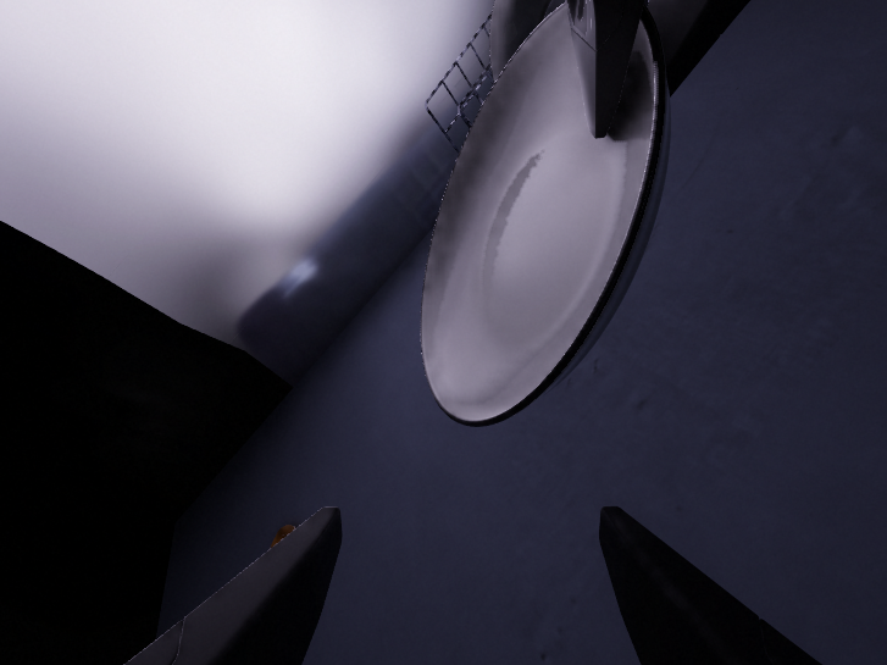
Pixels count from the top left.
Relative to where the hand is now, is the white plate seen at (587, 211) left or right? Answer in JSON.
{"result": "right"}
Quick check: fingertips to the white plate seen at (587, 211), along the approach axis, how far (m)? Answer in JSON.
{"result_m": 0.064}
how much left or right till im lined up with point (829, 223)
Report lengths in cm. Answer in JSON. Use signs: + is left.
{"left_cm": -23.1}
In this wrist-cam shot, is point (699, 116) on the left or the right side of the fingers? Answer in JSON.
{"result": "right"}
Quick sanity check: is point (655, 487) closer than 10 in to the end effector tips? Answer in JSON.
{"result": true}
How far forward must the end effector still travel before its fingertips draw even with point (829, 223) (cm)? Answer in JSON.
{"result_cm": 15.6}
